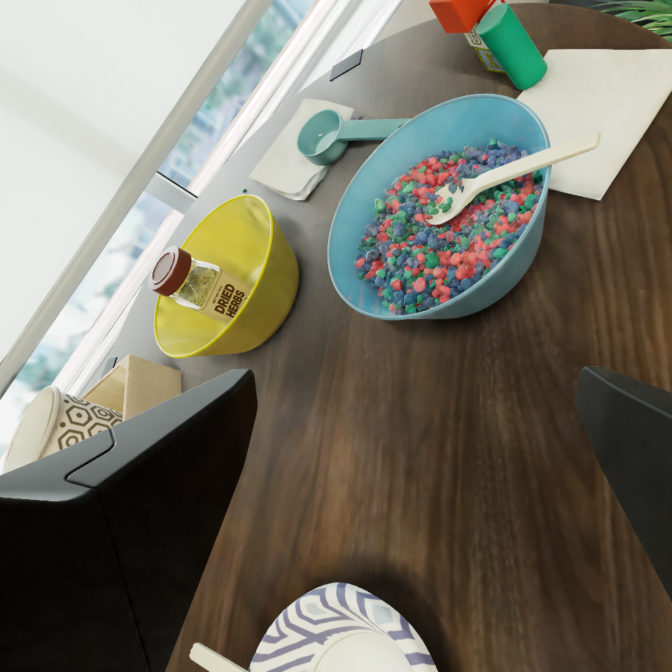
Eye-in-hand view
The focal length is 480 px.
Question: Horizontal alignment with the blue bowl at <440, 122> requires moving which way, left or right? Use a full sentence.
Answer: Relative to the end effector, the blue bowl at <440, 122> falls on the right.

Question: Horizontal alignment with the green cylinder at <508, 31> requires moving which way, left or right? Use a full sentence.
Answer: Relative to the end effector, the green cylinder at <508, 31> falls on the right.

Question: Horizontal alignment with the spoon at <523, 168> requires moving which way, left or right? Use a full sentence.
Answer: Relative to the end effector, the spoon at <523, 168> falls on the right.

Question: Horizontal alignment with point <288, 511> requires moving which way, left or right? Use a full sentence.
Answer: Relative to the end effector, point <288, 511> falls on the left.

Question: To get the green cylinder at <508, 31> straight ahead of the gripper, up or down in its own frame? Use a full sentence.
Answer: In the gripper's frame, the vertical direction toward the green cylinder at <508, 31> is up.

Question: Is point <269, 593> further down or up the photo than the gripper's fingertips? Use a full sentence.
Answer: Point <269, 593> is further down in the photo.

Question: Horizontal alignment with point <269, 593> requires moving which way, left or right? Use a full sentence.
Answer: Relative to the end effector, point <269, 593> falls on the left.

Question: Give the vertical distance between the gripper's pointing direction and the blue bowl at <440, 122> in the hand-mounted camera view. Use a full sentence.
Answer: The up/down offset of the blue bowl at <440, 122> from the tool axis, in the gripper's frame, is 2.4 in up.

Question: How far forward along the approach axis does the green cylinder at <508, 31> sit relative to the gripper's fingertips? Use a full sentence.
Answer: Ignoring sideways offset, the green cylinder at <508, 31> is ahead of the fingertips along the gripper's axis by 12.8 in.

